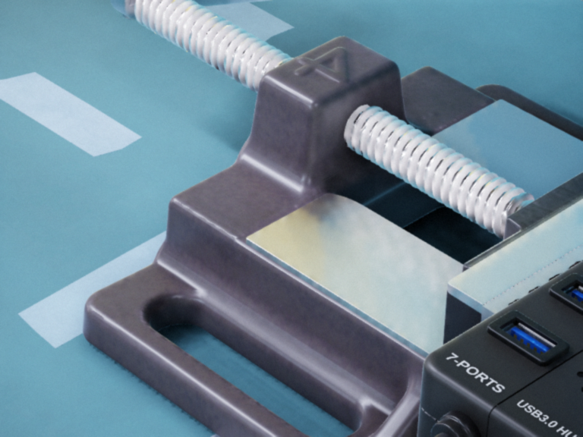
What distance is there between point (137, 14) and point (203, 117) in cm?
4.5

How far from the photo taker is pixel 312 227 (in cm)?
58.2

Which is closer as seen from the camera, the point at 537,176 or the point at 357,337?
the point at 357,337

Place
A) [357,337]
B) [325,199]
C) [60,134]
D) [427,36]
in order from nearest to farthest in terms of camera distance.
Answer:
[357,337], [325,199], [60,134], [427,36]

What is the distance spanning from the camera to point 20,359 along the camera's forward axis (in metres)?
0.59

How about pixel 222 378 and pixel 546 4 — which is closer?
pixel 222 378

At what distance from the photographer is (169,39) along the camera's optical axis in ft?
2.12

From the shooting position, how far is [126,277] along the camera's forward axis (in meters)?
0.60

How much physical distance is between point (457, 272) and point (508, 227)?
0.073ft

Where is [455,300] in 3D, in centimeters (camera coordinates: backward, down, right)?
(-52.2, 1.9, 3.8)

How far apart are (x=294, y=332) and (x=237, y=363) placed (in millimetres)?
21

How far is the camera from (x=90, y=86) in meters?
0.70

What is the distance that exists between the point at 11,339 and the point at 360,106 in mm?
111

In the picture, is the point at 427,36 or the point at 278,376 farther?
the point at 427,36

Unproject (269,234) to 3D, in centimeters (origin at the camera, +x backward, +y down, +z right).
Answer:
(-57.9, 0.4, -0.6)

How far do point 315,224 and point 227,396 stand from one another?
0.05 metres

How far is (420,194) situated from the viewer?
0.63 meters

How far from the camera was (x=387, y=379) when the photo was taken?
553 mm

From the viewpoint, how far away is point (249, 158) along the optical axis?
0.61m

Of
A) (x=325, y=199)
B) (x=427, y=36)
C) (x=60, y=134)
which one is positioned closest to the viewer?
(x=325, y=199)

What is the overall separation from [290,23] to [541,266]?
0.22 metres

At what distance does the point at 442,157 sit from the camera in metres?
0.58

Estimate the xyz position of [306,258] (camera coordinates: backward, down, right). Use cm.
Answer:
(-57.1, 1.0, 0.4)
